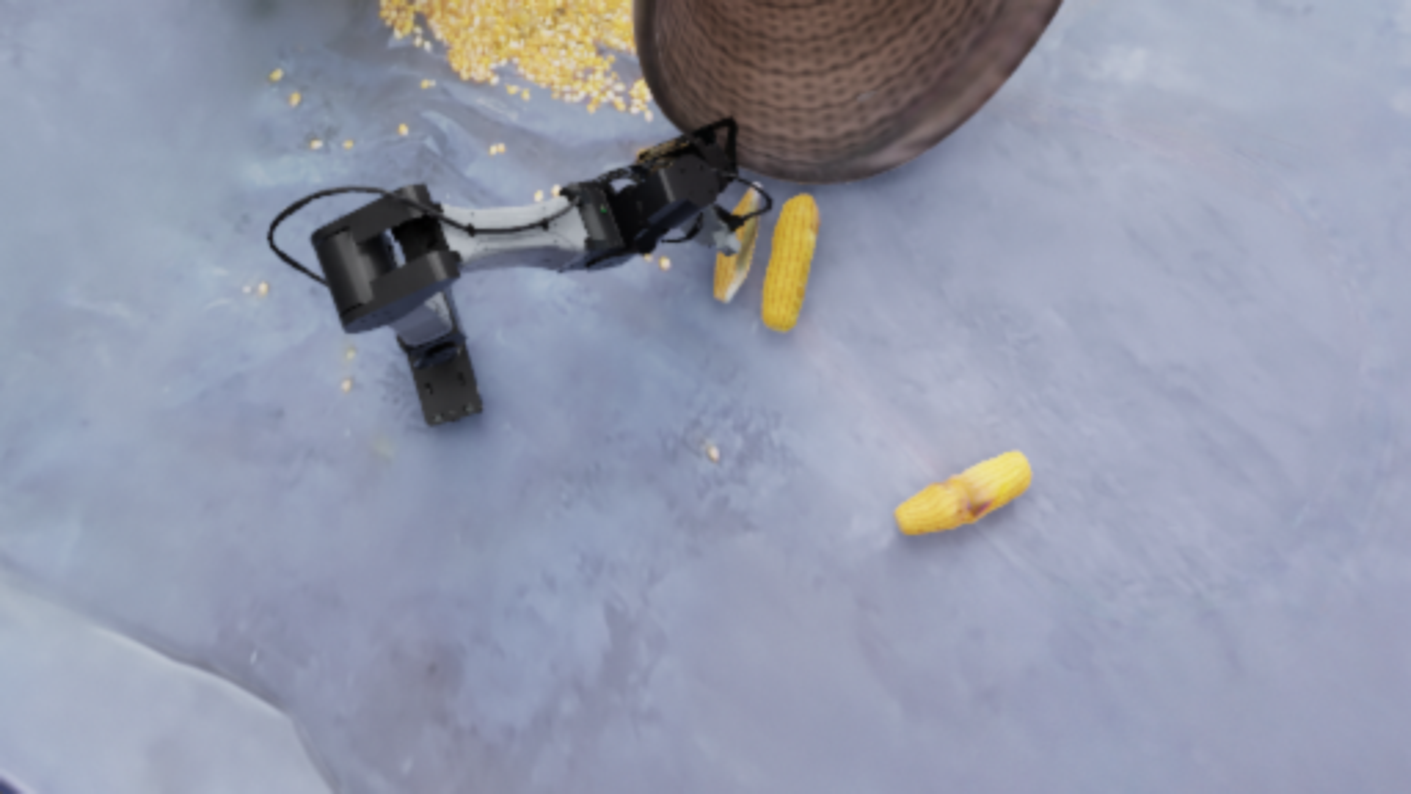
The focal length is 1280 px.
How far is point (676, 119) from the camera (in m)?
1.429
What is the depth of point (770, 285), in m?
1.519
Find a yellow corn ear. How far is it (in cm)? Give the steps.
Position in the image: (968, 486)
Endpoints: (898, 525), (1030, 470)
Size in the image = sqrt((1030 - 898)^2 + (525 - 470)^2) = 143 px
True size ≈ 16.5 cm
Distance = focal length * true size / size in the image = 1280 * 16.5 / 143 = 147.7 cm
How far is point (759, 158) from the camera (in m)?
1.520
